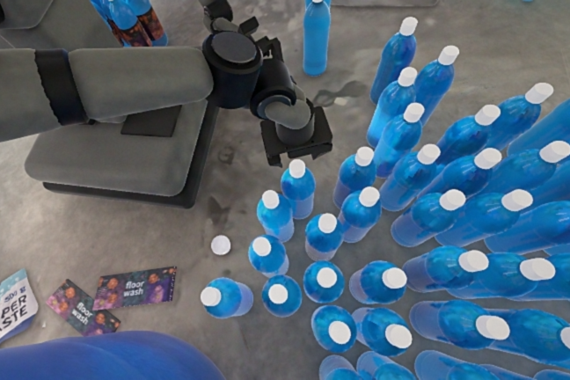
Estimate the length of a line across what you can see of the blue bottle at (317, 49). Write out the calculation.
Real span ≈ 22.6 cm
Edges: (317, 2), (317, 75)
Span in pixels = 75 - 2 = 73 px
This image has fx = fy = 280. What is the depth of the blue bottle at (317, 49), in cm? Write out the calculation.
Depth = focal length * real span / span in pixels = 280 * 22.6 / 73 = 86.7 cm
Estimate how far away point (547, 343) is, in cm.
41.4
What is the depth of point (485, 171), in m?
0.514
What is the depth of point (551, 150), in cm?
47.4
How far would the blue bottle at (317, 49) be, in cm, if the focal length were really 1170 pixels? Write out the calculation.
Depth = focal length * real span / span in pixels = 1170 * 22.6 / 73 = 362.2 cm
